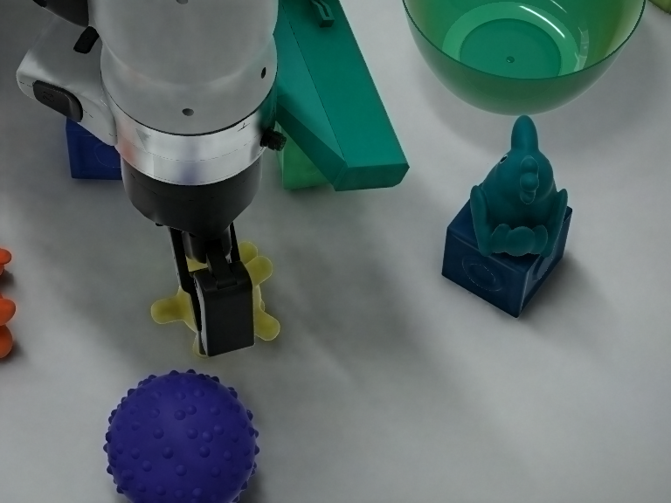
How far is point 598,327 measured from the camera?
1.316m

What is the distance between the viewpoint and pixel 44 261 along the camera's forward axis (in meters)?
1.331

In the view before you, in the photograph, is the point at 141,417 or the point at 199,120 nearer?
the point at 199,120

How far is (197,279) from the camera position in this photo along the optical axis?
1164 millimetres

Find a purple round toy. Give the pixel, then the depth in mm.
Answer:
(205, 441), 1183 mm

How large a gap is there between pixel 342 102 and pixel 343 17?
61 millimetres

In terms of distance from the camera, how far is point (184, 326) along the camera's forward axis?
1310 millimetres

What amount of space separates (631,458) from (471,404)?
9.7cm

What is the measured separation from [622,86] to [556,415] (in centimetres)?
24.3

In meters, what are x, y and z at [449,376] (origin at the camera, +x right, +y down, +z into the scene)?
(0.067, 0.074, 1.297)

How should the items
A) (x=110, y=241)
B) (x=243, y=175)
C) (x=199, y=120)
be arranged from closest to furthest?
(x=199, y=120), (x=243, y=175), (x=110, y=241)

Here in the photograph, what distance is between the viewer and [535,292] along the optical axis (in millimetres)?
1323

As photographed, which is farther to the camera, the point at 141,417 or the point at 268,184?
the point at 268,184

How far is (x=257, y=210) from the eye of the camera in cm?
135.4

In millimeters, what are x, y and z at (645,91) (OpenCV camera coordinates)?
(197, -102, 1408)

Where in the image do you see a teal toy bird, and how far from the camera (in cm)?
[518, 215], 125.5 cm

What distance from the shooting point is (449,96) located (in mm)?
1402

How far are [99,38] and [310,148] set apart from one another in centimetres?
12.1

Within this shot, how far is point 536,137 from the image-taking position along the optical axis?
1.251m
